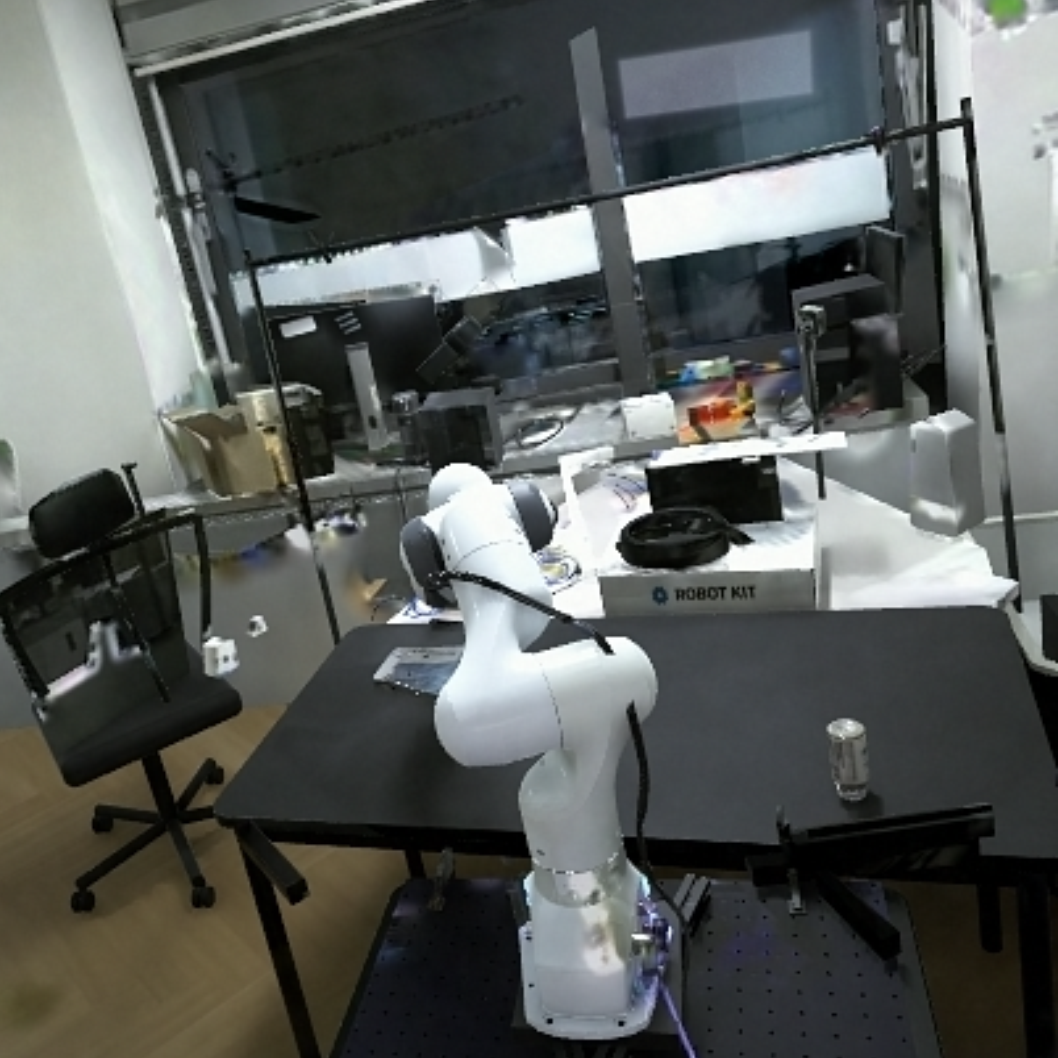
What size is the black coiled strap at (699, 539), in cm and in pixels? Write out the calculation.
True size ≈ 26.5 cm
Endpoints: (619, 539), (752, 539)
Apparent size = 752 - 619 = 133 px
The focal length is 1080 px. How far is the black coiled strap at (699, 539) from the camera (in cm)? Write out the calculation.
Distance = focal length * true size / apparent size = 1080 * 26.5 / 133 = 215.2 cm
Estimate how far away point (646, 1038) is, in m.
1.183
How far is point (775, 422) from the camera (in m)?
3.049
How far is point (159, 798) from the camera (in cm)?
299.5
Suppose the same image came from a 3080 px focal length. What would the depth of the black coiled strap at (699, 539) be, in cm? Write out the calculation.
Distance = focal length * true size / apparent size = 3080 * 26.5 / 133 = 613.7 cm
